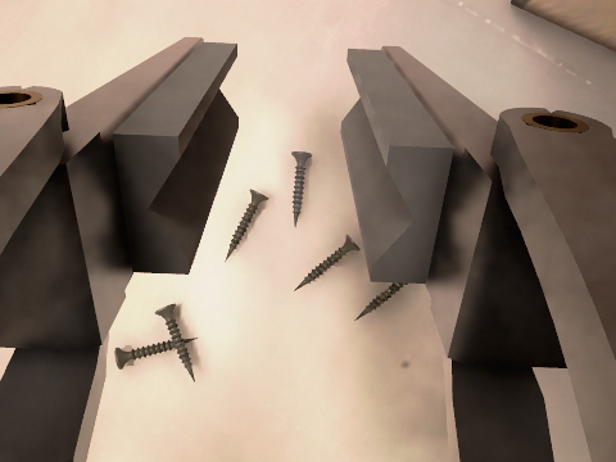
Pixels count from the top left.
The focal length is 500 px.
[request] Does the extended centerline of the gripper come within 4.2 cm of the dark screw located at (182, 353)?
A: No B: Yes
[reply] A
[request] you're the gripper. is the screw located at (299, 159) less than 3 cm from your fingertips?
A: Yes B: No
[reply] B
[request] How far does the spot at pixel (354, 275) sit to either side of the jaws?
A: right 2.1 cm B: left 2.1 cm
[reply] A
[request] State the gripper-frame displacement from the fingertips to the spot at pixel (566, 383).
A: right 9.1 cm / up 9.8 cm / forward 0.6 cm B: right 9.1 cm / down 9.8 cm / forward 0.6 cm C: left 9.1 cm / up 9.8 cm / forward 0.6 cm D: left 9.1 cm / down 9.8 cm / forward 0.6 cm
[reply] B
[request] I need the approach-axis distance from the fingertips to the dark screw located at (182, 353). Use cm.
[reply] 0.7 cm
[request] Guess how far the spot at pixel (354, 275) is from the lens.
A: 25.0 cm B: 52.3 cm C: 17.3 cm D: 36.2 cm
[reply] C
